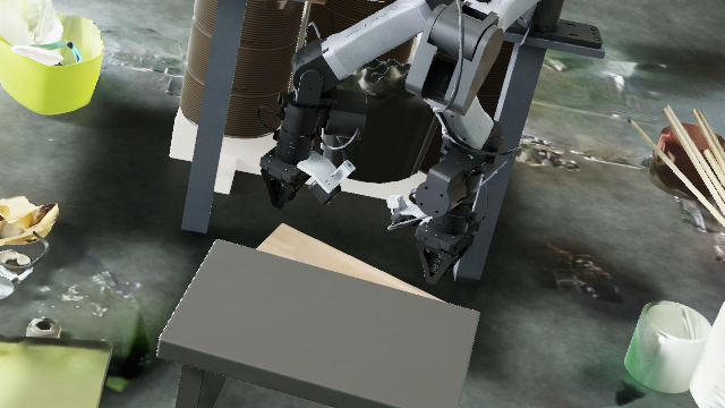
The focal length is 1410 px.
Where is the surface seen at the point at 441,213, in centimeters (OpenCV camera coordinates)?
(11.6, 1.4, 206.4)

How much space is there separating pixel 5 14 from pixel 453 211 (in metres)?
1.039

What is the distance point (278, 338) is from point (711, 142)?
0.848 m

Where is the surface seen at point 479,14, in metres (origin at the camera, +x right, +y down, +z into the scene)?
(0.159, -0.257, 1.901)

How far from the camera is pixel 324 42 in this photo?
2.176 metres

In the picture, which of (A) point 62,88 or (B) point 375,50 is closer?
(B) point 375,50

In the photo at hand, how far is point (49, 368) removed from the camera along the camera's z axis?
1900 mm

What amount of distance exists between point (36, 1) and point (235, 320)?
3.498 ft

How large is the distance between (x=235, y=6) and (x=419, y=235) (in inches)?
17.51

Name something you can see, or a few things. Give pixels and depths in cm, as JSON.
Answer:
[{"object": "open container", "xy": [665, 365], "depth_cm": 216.8}, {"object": "low stool", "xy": [367, 353], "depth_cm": 179.7}]

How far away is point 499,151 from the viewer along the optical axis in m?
2.087

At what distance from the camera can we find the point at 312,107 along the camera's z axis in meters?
2.195

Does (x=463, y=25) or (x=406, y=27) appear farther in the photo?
(x=406, y=27)

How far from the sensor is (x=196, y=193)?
89.11 inches

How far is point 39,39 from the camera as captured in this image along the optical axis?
263.3 cm

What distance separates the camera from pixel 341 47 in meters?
2.142

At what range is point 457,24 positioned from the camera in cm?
186.7

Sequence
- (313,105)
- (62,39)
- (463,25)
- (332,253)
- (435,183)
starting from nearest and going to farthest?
(463,25) < (435,183) < (313,105) < (332,253) < (62,39)
